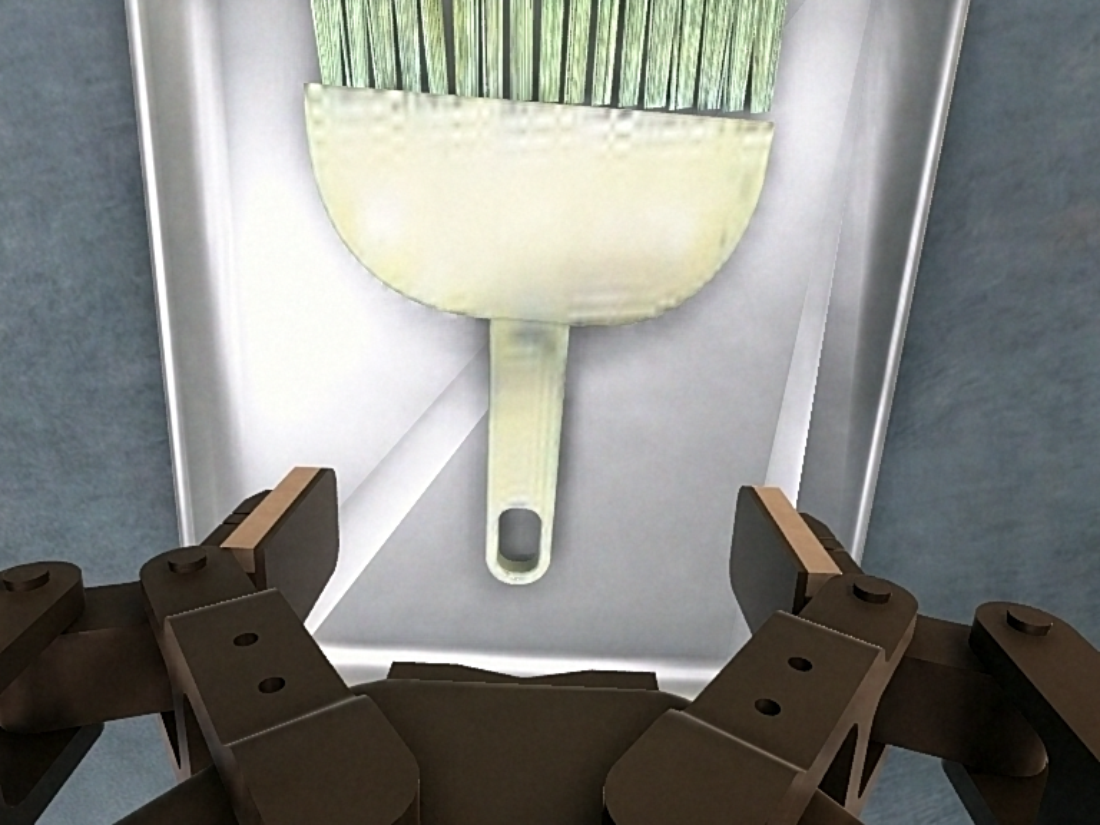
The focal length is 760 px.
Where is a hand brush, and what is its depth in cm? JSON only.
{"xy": [431, 205], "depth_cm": 20.1}
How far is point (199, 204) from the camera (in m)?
0.201
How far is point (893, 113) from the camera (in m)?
0.196
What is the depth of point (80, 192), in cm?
20.9
